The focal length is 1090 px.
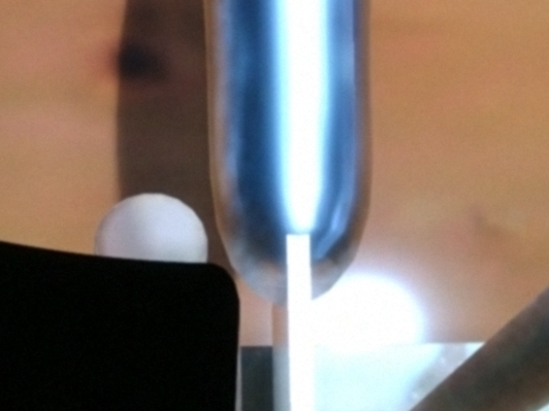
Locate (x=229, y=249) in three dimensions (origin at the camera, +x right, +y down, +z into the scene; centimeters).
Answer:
(-0.4, 0.4, 10.9)

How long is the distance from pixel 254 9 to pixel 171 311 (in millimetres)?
91

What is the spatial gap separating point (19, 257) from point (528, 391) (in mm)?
106

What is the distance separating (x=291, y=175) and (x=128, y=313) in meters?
0.08

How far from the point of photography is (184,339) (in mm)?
19

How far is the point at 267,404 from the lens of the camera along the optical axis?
0.18 metres

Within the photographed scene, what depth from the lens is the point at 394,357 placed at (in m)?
0.18

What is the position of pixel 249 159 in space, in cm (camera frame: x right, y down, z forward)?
(-0.2, -0.4, 10.4)

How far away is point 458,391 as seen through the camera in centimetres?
13.5

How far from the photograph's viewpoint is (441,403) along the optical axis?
14.3cm

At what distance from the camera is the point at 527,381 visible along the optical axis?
0.380 feet

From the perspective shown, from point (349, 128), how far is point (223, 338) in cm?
8.7

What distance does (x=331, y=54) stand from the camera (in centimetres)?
10.7

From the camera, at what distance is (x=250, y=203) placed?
0.338 ft

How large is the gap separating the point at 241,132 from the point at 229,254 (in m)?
0.01

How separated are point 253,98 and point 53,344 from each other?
8.7cm

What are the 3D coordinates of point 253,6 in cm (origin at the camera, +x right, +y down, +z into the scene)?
(-0.2, -2.0, 10.7)

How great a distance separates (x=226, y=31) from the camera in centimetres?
10.9
